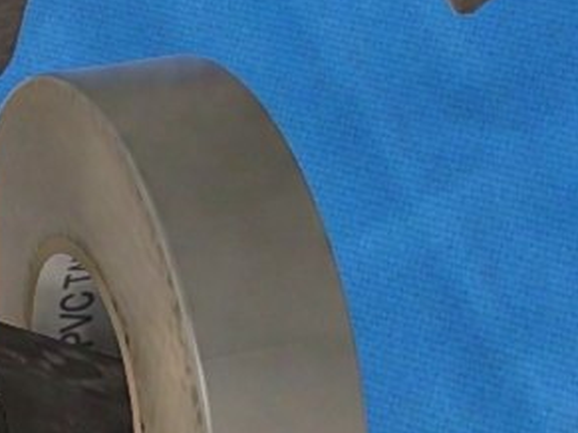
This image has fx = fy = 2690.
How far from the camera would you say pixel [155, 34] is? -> 56.5 cm
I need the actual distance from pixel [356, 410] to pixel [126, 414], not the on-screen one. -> 4.2 cm
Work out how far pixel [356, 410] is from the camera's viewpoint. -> 28.9 cm
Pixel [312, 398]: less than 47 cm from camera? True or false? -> true
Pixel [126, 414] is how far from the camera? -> 32.1 cm
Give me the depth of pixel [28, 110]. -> 31.7 cm
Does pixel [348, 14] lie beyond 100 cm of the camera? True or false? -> false
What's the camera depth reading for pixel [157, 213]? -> 28.6 cm
